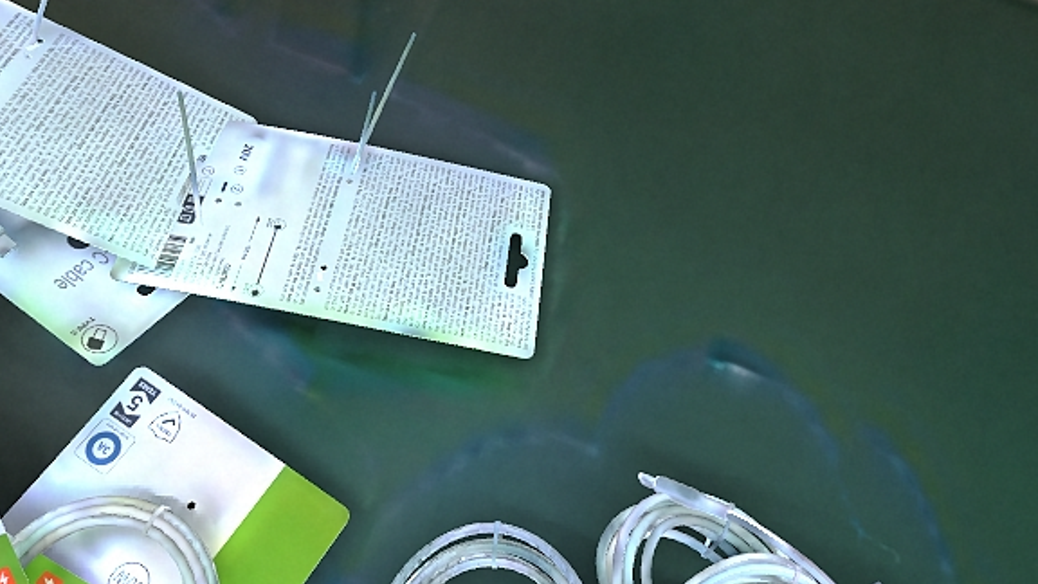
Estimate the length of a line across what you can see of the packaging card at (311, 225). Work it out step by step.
Physical size ≈ 16.6 cm
Endpoints: (176, 200), (542, 269)
Size in the image = √((542 - 176)² + (269 - 200)²) = 372 px
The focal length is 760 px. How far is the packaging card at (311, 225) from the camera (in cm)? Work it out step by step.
Depth = focal length · physical size / size in the image = 760 · 16.6 / 372 = 33.9 cm
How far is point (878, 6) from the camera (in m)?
0.496
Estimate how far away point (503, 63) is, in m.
0.432
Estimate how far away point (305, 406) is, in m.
0.313
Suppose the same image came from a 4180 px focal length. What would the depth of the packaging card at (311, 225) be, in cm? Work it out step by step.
Depth = focal length · physical size / size in the image = 4180 · 16.6 / 372 = 186.5 cm
